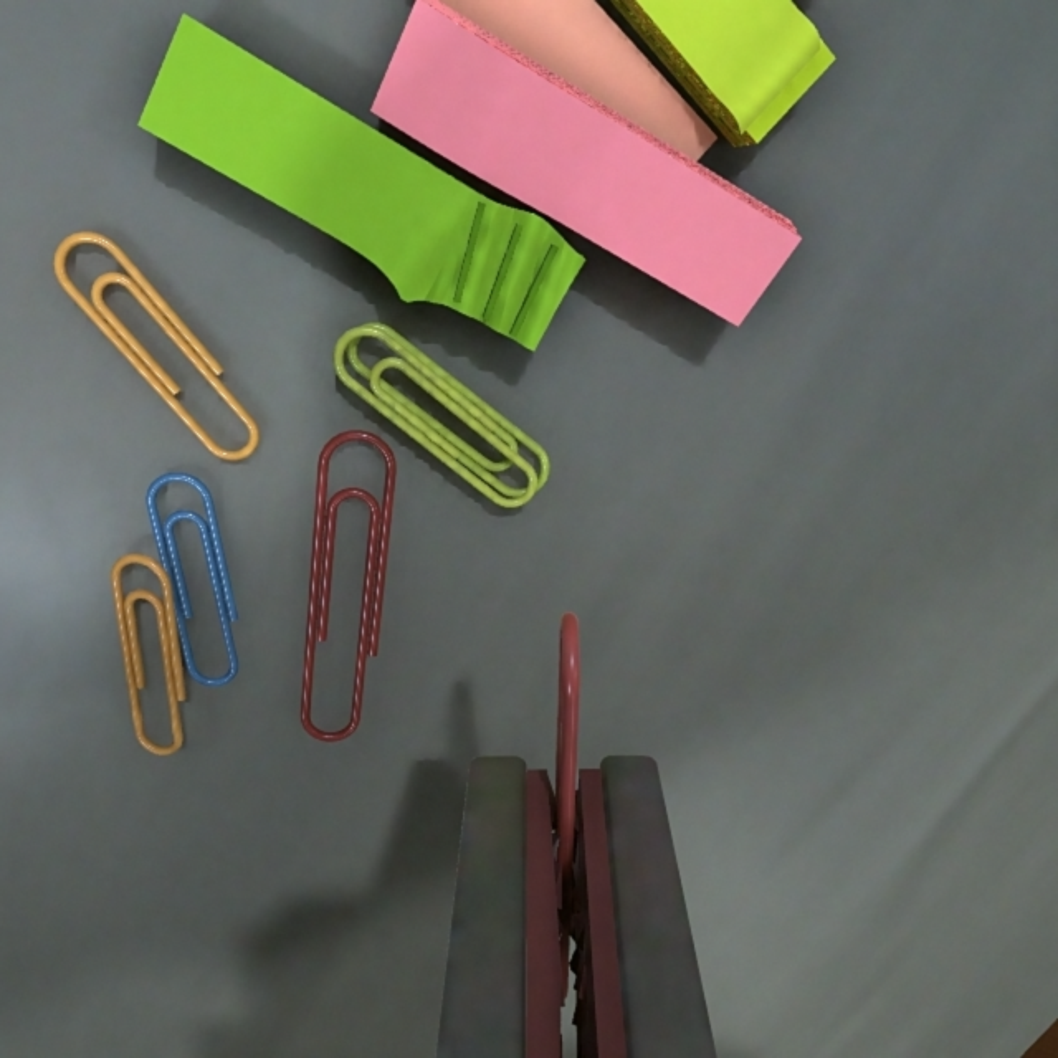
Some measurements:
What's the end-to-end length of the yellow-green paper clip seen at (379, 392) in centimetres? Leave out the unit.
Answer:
3.3
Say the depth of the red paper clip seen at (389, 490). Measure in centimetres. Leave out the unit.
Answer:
12.2
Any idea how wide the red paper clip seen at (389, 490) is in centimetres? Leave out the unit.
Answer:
1.0
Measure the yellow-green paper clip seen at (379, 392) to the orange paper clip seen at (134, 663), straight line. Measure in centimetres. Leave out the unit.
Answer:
5.3
